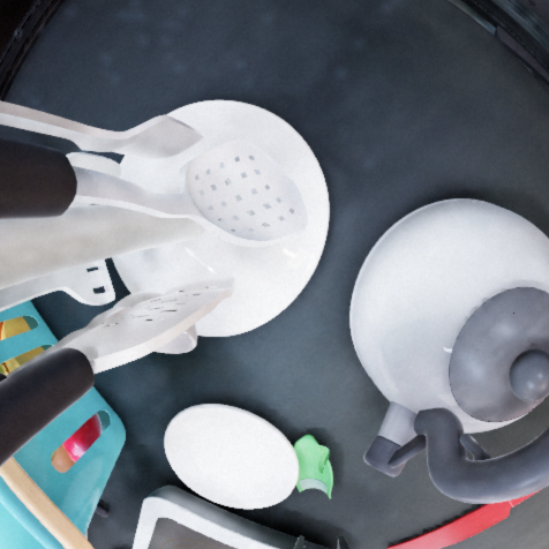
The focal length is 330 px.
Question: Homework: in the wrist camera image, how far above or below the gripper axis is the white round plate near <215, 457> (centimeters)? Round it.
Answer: up by 2

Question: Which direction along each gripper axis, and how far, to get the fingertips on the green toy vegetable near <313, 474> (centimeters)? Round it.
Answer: left by 0, up by 1, forward by 8

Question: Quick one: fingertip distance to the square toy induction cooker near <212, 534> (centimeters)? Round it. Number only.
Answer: 12

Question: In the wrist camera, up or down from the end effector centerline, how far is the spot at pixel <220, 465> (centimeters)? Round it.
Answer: up by 1

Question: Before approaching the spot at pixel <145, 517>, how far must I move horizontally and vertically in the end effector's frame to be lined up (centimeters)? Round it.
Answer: left by 14, down by 4

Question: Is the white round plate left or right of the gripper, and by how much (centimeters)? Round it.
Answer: left by 7

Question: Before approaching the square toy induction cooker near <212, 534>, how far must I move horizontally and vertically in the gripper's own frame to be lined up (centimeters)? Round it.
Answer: left by 8, down by 5

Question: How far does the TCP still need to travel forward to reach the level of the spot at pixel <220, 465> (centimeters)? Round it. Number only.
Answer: 8

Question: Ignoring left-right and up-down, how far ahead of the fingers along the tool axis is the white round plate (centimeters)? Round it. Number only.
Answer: 8

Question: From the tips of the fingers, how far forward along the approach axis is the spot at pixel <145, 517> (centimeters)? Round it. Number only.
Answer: 8

